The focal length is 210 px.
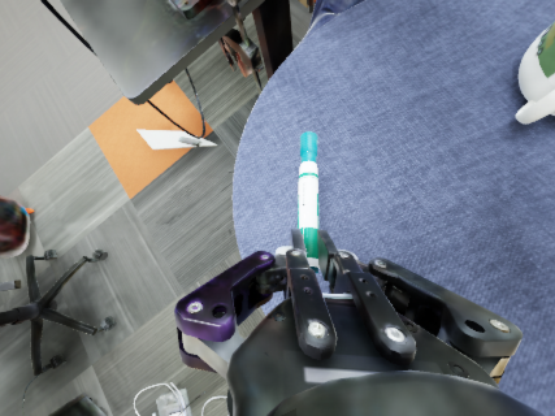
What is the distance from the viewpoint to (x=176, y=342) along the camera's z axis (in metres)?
1.00

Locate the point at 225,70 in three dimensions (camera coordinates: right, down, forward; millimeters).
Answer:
(-308, -790, 1224)

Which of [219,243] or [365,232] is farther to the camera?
[219,243]

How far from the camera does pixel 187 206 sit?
43.85 inches

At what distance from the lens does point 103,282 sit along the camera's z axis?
110.7 centimetres

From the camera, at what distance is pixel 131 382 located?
39.30 inches

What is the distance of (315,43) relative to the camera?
32.5 centimetres

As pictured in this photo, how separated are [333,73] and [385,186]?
17.9 centimetres

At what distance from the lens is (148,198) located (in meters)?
1.16

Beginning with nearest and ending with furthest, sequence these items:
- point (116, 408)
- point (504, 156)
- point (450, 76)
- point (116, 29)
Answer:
1. point (504, 156)
2. point (450, 76)
3. point (116, 29)
4. point (116, 408)

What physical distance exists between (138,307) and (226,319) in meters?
1.29

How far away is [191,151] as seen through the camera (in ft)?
3.83

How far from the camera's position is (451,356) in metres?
0.07

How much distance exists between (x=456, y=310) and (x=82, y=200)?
5.486 ft

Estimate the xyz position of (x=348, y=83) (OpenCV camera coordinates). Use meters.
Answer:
(0.098, -0.174, 0.307)

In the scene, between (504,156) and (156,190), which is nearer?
(504,156)

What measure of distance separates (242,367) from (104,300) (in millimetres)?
1440
